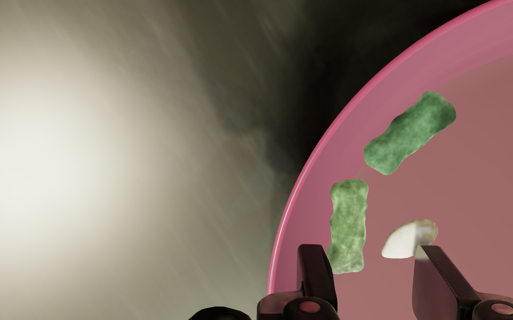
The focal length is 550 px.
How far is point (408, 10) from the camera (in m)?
0.160
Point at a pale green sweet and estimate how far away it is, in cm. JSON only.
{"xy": [349, 231], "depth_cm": 16.3}
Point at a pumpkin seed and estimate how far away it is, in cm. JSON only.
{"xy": [408, 238], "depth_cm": 17.0}
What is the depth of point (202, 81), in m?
0.166
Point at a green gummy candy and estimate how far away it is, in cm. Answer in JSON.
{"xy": [418, 127], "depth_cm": 15.7}
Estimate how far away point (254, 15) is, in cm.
16.2
